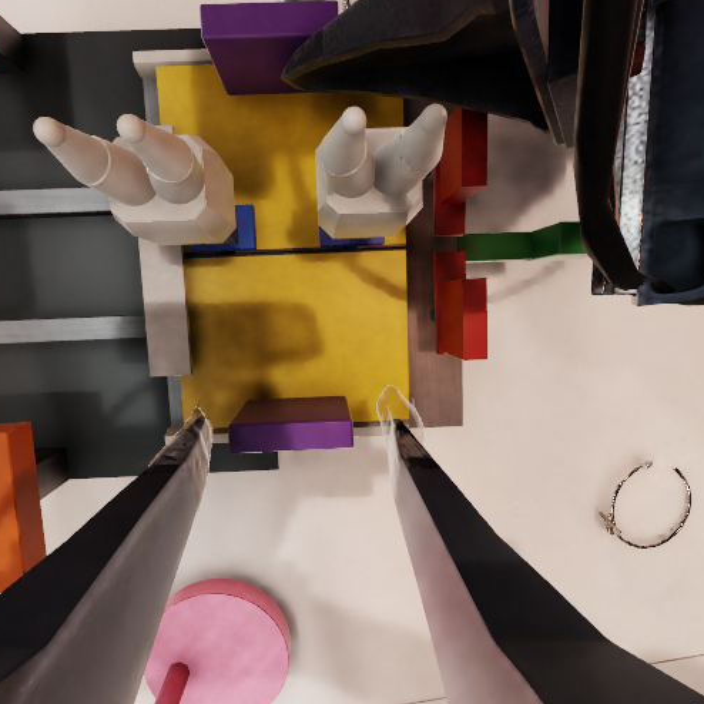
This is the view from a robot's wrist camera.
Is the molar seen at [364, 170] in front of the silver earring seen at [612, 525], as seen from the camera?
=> yes
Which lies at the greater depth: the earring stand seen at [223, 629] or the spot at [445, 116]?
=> the earring stand seen at [223, 629]
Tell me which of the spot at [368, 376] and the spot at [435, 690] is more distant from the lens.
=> the spot at [435, 690]
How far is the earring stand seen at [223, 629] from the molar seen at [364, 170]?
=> 245 mm
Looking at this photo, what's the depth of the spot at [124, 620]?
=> 66 mm
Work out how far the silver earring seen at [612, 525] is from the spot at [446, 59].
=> 247 mm
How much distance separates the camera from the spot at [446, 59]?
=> 88 mm
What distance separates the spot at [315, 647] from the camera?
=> 214 mm
